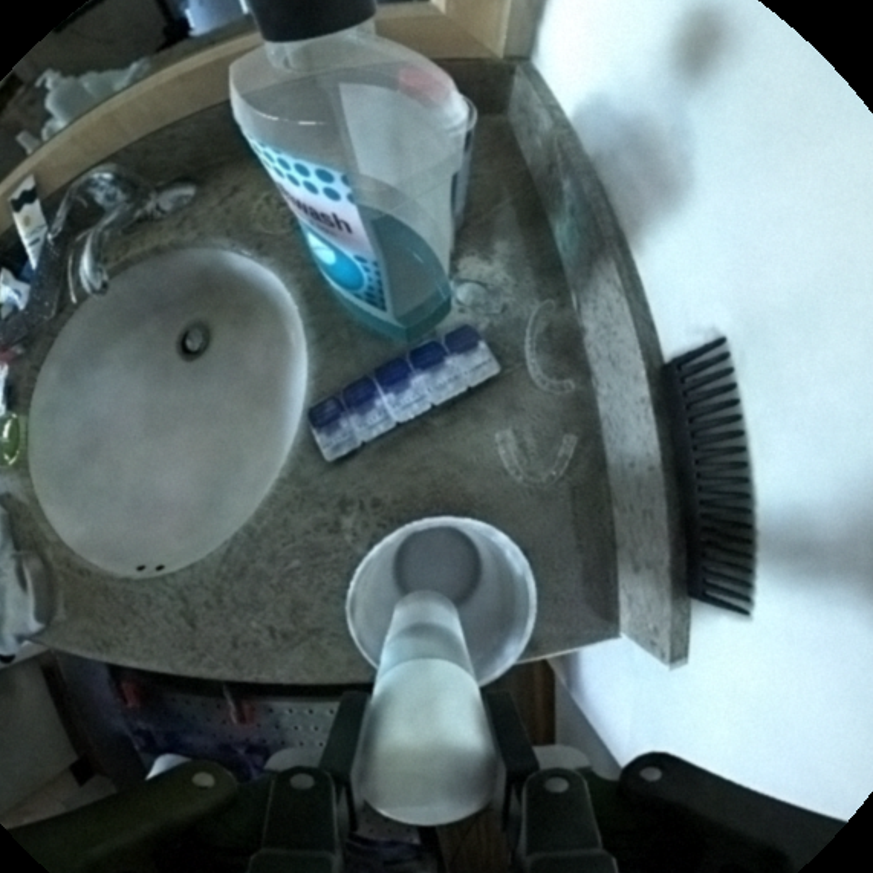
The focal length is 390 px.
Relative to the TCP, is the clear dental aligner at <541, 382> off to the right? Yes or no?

yes

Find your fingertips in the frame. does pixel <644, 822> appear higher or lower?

lower

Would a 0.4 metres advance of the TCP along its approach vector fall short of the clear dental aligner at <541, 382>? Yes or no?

no

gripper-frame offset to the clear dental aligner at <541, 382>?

right: 0.089 metres, up: 0.146 metres and forward: 0.176 metres

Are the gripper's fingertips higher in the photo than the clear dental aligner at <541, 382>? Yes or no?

no

